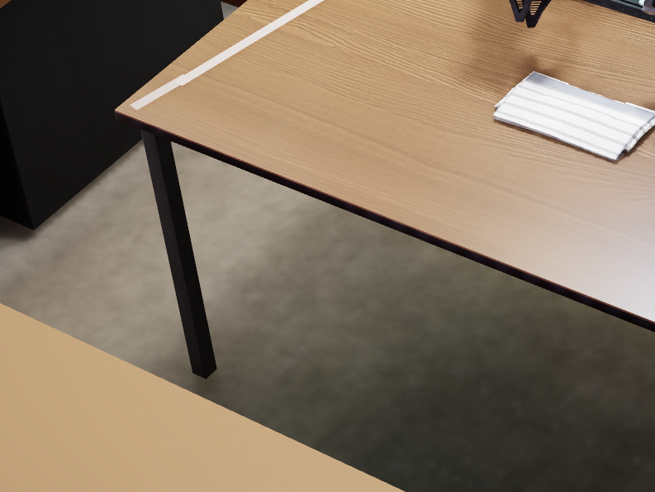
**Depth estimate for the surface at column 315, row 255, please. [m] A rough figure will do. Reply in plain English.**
5.4 m, roughly.

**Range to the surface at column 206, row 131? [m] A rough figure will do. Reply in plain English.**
Somewhere near 4.6 m.

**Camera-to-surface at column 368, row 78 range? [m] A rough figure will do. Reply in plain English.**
Looks like 4.7 m.

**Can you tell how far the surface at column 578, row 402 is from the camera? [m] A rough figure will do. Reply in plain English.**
Roughly 4.9 m from the viewpoint.

